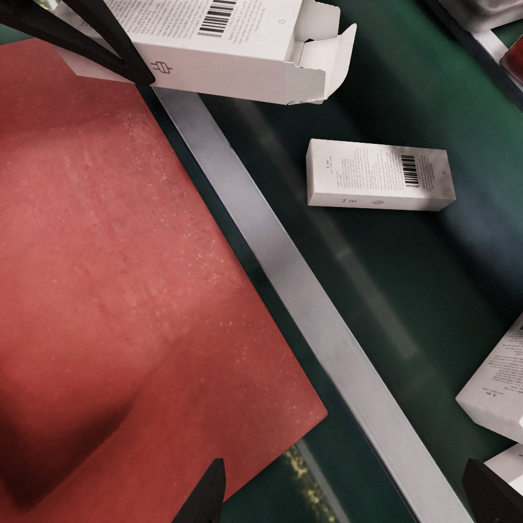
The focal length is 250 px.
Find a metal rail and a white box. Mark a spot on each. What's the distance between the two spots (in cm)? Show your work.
Metal rail: at (279, 251), depth ≈ 23.9 cm
White box: at (341, 170), depth ≈ 25.1 cm
Gap in the image plane ≈ 10.4 cm
Depth gap = 25.1 − 23.9 = 1.2 cm
Total distance = √(gap in the image plane² + depth gap²) = √(10.4² + 1.2²) = 10.5 cm
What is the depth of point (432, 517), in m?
0.201
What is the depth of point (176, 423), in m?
0.191
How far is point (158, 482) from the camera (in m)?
0.180
